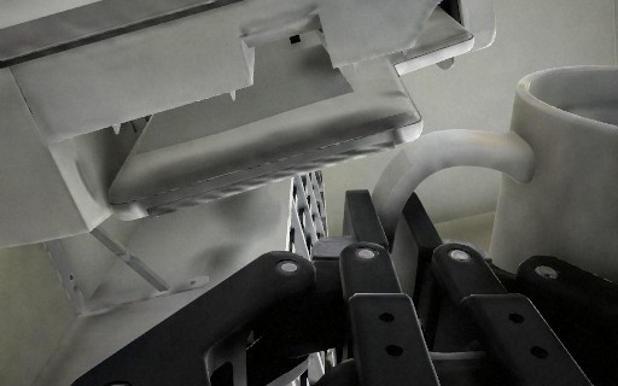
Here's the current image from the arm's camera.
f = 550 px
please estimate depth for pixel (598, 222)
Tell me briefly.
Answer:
Roughly 5.2 in from the viewpoint.
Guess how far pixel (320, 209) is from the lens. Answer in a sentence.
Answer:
The camera is 72.7 in from pixel (320, 209).
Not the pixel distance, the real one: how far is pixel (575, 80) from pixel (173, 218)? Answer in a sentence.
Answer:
It comes to 38.8 in.
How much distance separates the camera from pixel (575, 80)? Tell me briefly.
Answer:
About 7.3 in from the camera.
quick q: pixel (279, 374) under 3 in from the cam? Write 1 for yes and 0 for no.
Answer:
0
